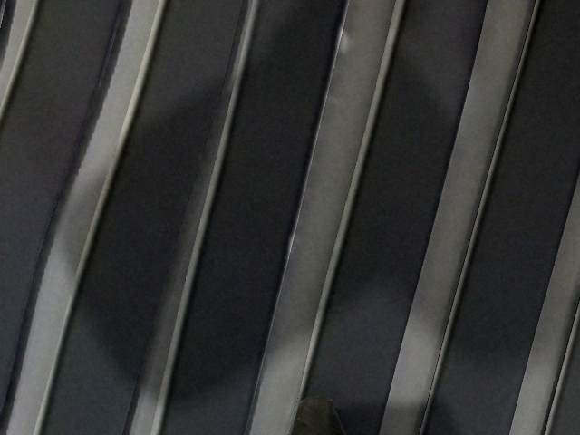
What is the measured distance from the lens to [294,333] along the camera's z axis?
111 millimetres

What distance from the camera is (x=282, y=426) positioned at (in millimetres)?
110

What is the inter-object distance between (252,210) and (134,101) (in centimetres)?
4.8

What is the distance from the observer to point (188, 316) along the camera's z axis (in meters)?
0.11

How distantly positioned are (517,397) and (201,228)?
0.343ft

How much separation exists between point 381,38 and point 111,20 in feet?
0.27

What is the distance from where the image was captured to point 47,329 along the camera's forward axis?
112mm

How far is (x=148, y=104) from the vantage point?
0.11 meters

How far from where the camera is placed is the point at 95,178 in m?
0.11

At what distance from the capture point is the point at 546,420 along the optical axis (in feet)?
0.36

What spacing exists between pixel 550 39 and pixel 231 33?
0.09 metres

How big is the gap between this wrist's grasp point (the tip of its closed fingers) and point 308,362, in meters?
0.02

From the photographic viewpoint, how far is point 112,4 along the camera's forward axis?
0.359ft

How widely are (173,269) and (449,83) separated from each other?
0.326 feet

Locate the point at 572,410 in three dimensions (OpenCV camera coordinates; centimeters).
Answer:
(8.2, 5.6, 10.6)

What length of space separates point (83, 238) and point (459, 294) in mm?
113

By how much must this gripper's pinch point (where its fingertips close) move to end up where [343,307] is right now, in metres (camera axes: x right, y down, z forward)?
(0.009, -0.023, 0.015)

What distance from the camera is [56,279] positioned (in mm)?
112

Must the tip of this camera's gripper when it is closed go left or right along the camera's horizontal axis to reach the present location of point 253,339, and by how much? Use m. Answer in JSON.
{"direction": "left", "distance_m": 0.017}

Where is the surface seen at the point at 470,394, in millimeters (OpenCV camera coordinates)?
(53, 52, 107)

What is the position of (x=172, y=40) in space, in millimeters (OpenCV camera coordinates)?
(-35, -53, 109)
